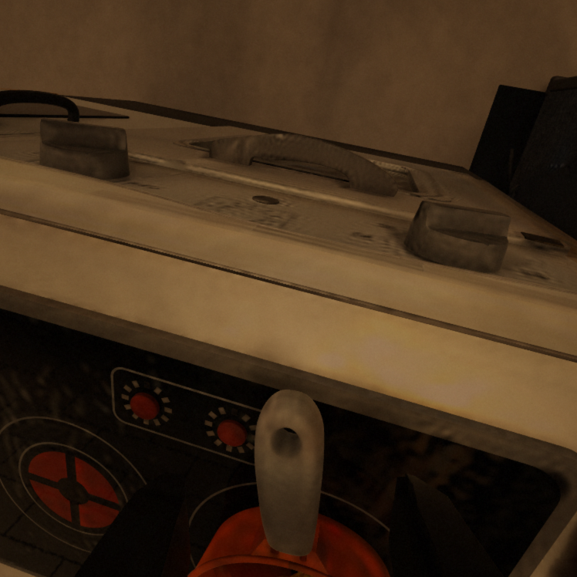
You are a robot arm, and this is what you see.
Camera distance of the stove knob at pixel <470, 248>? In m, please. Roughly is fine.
0.15 metres
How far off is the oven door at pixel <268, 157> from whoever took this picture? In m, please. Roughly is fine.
0.26 metres
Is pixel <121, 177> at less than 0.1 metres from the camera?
no
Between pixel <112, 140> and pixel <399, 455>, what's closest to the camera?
pixel <399, 455>
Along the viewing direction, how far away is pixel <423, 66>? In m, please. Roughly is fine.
0.67 metres
